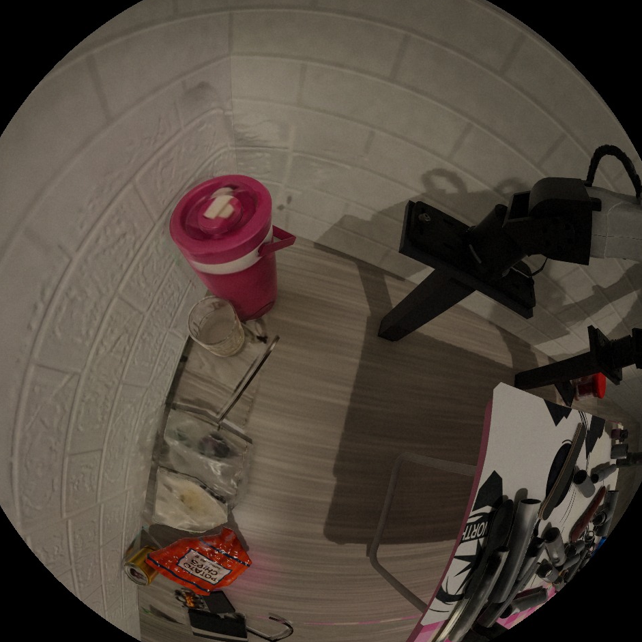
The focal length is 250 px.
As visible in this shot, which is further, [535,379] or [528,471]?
[535,379]

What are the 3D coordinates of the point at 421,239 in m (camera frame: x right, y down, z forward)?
(0.105, -0.084, 0.236)

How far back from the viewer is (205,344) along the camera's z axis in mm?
365

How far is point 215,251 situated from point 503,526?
461mm

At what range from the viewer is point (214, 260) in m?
0.284

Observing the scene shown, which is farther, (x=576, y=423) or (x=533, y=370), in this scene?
(x=533, y=370)

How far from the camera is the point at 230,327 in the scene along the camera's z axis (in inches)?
18.78

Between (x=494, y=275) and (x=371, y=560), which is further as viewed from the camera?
(x=371, y=560)

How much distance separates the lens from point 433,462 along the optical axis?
0.345 m

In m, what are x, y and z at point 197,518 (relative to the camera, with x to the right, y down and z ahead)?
(-0.219, 0.355, 0.313)

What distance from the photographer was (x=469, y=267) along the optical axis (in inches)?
9.33

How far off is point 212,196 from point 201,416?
374 mm

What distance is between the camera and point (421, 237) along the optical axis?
23.7 centimetres

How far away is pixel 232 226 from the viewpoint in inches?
11.48

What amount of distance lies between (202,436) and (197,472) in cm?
7.2

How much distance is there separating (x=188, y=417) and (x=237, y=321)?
0.682 feet

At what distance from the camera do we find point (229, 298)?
0.389 metres
